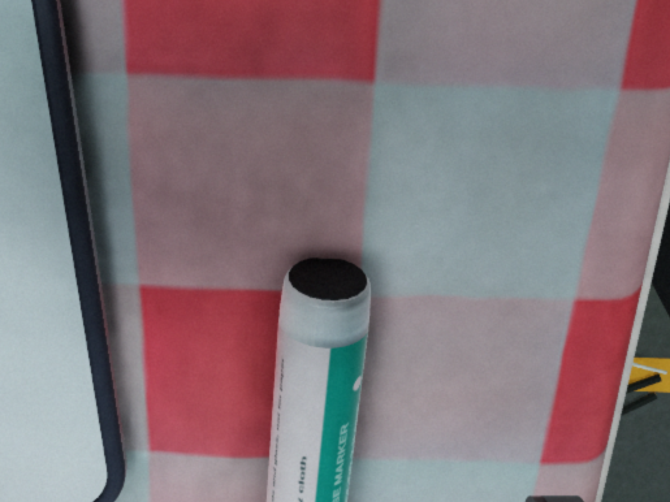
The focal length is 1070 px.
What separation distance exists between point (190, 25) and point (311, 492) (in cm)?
9.0

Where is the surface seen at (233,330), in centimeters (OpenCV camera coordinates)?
(-1.9, 1.5, 20.2)

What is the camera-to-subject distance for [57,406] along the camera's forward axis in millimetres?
203

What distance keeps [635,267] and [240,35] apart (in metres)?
0.09

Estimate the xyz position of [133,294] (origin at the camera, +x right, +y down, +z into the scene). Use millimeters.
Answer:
(-38, 8, 197)

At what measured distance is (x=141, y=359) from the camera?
0.673 ft

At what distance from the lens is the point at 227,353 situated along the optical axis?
20.5 cm

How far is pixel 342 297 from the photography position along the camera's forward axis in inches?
7.19

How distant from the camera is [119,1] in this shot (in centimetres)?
16.9

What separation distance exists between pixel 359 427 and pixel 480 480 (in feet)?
0.10

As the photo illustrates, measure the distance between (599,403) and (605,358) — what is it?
1.1cm

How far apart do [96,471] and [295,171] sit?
0.08 metres

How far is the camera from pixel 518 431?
21.7 centimetres

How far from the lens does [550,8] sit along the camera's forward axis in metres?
0.17

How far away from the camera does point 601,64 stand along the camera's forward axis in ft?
0.58

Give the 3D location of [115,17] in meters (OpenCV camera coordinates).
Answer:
(-0.035, -0.037, 0.170)

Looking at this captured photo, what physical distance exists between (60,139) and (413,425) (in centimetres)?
9.1

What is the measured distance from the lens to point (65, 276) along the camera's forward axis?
0.616ft
